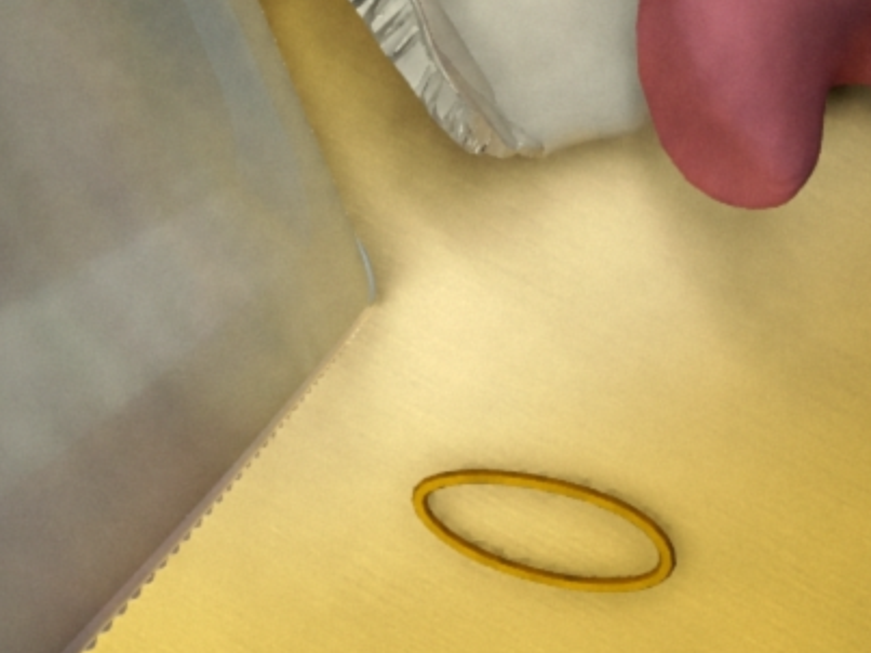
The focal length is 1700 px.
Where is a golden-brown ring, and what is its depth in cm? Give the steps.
Pixel: (446, 532)
Opposite edges: (413, 497), (676, 563)
Apparent span = √((676 - 413)² + (563 - 497)²) = 271 px
Actual span ≈ 6.5 cm
Depth = focal length · actual span / apparent span = 1700 · 6.5 / 271 = 40.8 cm
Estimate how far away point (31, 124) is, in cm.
26.3
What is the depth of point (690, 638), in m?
0.414
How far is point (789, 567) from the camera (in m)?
0.401
